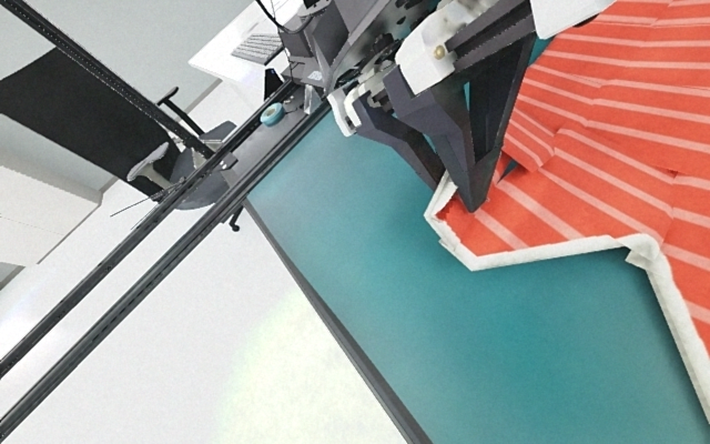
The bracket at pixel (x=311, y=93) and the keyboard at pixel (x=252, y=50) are 0.679 m apart.
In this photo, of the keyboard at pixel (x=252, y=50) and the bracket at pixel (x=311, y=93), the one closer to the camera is the bracket.
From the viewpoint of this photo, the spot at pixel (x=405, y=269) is 0.196 m away.
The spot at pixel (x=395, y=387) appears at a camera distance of 0.159 m.
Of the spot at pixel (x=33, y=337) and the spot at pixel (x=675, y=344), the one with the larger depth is the spot at pixel (x=33, y=337).
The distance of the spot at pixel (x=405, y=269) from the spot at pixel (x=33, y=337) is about 0.705 m.
